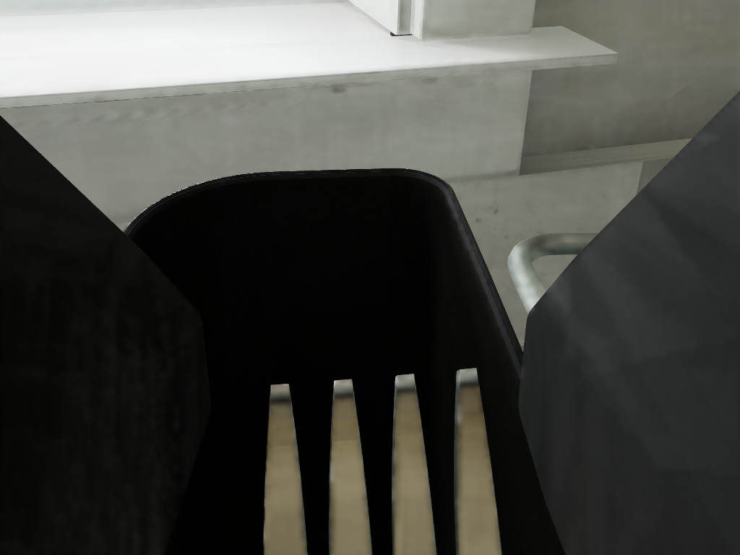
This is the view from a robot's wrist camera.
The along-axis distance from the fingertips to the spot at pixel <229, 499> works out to 2.9 inches.
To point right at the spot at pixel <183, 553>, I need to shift 1.6 inches left and 3.4 inches down.
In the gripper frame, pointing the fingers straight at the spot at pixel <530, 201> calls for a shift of 3.2 inches right and 3.6 inches down.
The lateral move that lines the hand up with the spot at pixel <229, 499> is 1.3 inches left.
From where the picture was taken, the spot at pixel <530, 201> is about 15.1 inches away.
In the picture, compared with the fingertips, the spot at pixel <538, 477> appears lower.
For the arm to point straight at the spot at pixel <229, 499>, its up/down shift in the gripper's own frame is 3.4 inches down.
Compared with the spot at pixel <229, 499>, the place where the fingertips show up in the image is higher.
